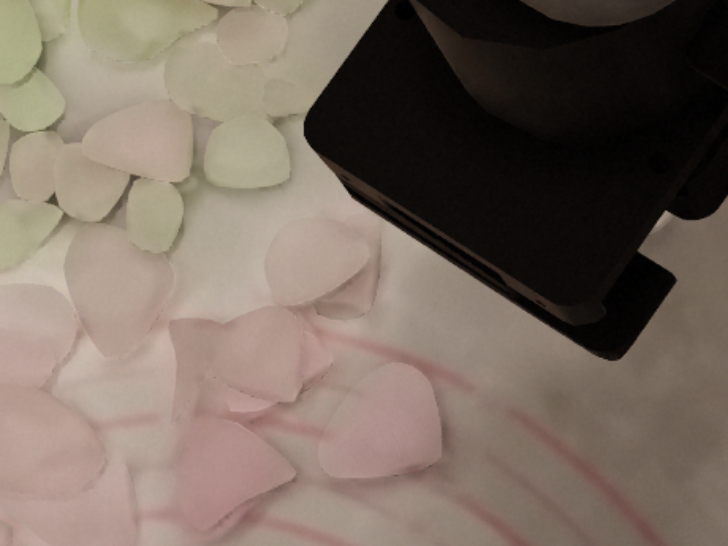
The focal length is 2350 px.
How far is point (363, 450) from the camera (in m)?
0.591
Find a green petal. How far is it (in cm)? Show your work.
Pixel: (41, 105)
Edge pixels: (1, 115), (52, 83)
Span in pixels = √((52 − 1)² + (115 − 83)²) = 60 px
Real span ≈ 1.6 cm
Distance from the camera = focal length × real span ÷ span in pixels = 2350 × 1.6 ÷ 60 = 62.7 cm
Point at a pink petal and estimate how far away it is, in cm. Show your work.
Pixel: (375, 432)
Edge pixels: (380, 367), (380, 477)
Span in pixels = 477 − 367 = 110 px
Real span ≈ 2.8 cm
Distance from the camera = focal length × real span ÷ span in pixels = 2350 × 2.8 ÷ 110 = 59.8 cm
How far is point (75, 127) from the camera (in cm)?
62.8
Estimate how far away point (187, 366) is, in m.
0.605
